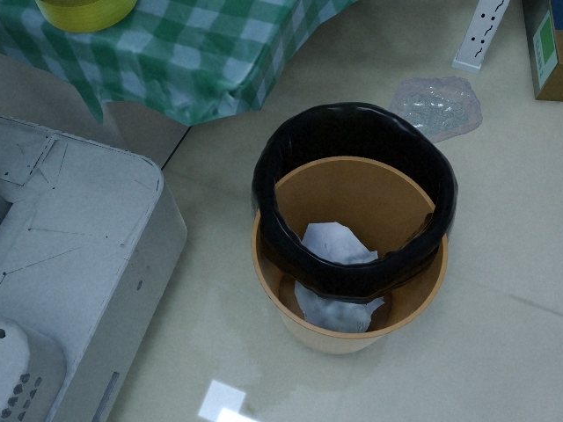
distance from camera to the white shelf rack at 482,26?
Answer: approximately 101.6 centimetres
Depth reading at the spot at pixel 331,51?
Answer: approximately 115.4 centimetres
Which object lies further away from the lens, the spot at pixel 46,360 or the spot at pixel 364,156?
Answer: the spot at pixel 364,156
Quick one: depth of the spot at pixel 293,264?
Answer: approximately 70.2 centimetres
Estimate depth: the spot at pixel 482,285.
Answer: approximately 93.0 centimetres
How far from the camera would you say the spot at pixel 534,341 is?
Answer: approximately 88.9 centimetres
